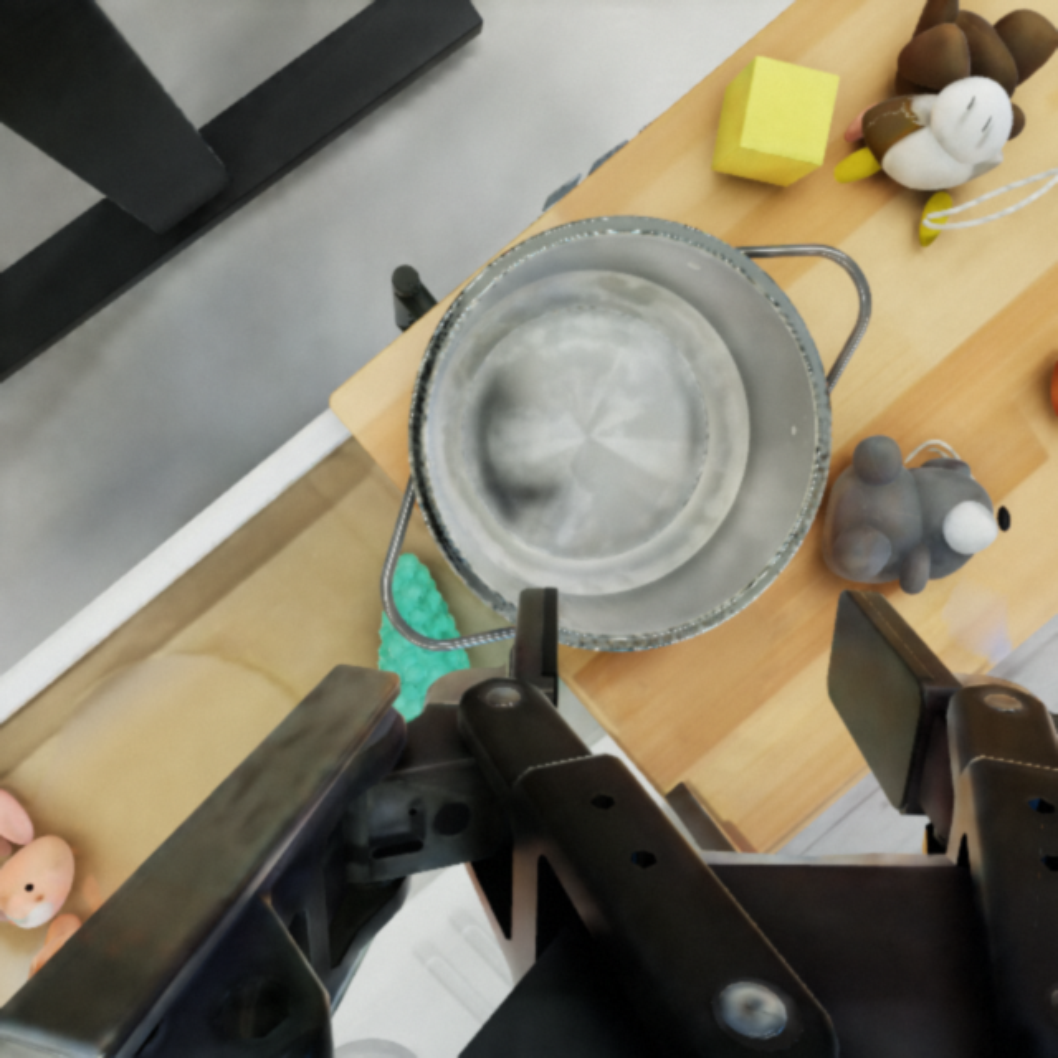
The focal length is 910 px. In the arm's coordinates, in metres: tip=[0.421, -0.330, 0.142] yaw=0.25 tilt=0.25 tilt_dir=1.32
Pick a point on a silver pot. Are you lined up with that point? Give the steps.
Silver pot: at (605, 352)
Spot straight below the gripper: (548, 519)
Error right in the image ~ 0.020 m
Error up in the image ~ 0.061 m
Image right, in the arm's axes = (cos(yaw), sin(yaw)) = (cos(0.25), sin(0.25)) = (0.969, 0.247)
Image up, in the arm's axes = (-sin(yaw), cos(yaw)) = (-0.247, 0.969)
Move = error right * image right + error up * image up = 0.020 * (0.969, 0.247) + 0.061 * (-0.247, 0.969) = (0.004, 0.064) m
Goal = tip + move = (0.421, -0.330) + (0.004, 0.064) = (0.425, -0.266) m
Length of the move = sqrt(0.004**2 + 0.064**2) = 0.064 m
Lined up (within 0.02 m)? 0.064 >= 0.02, so no
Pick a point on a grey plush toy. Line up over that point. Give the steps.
Grey plush toy: at (906, 541)
Spot straight below the gripper: (548, 519)
Error right in the image ~ 0.124 m
Error up in the image ~ -0.005 m
Image right, in the arm's axes = (cos(yaw), sin(yaw)) = (cos(0.25), sin(0.25)) = (0.969, 0.247)
Image up, in the arm's axes = (-sin(yaw), cos(yaw)) = (-0.247, 0.969)
Move = error right * image right + error up * image up = 0.124 * (0.969, 0.247) + (-0.005) * (-0.247, 0.969) = (0.121, 0.026) m
Goal = tip + move = (0.421, -0.330) + (0.121, 0.026) = (0.542, -0.304) m
Length of the move = sqrt(0.121**2 + 0.026**2) = 0.124 m
Lined up to begin with (within 0.02 m)? 0.124 >= 0.02, so no
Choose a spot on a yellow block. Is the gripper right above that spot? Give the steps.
Yellow block: at (759, 104)
Spot straight below the gripper: (548, 519)
Error right in the image ~ 0.062 m
Error up in the image ~ 0.139 m
Image right, in the arm's axes = (cos(yaw), sin(yaw)) = (cos(0.25), sin(0.25)) = (0.969, 0.247)
Image up, in the arm's axes = (-sin(yaw), cos(yaw)) = (-0.247, 0.969)
Move = error right * image right + error up * image up = 0.062 * (0.969, 0.247) + 0.139 * (-0.247, 0.969) = (0.026, 0.150) m
Goal = tip + move = (0.421, -0.330) + (0.026, 0.150) = (0.447, -0.180) m
Length of the move = sqrt(0.026**2 + 0.150**2) = 0.152 m
Lined up (within 0.02 m)? 0.152 >= 0.02, so no
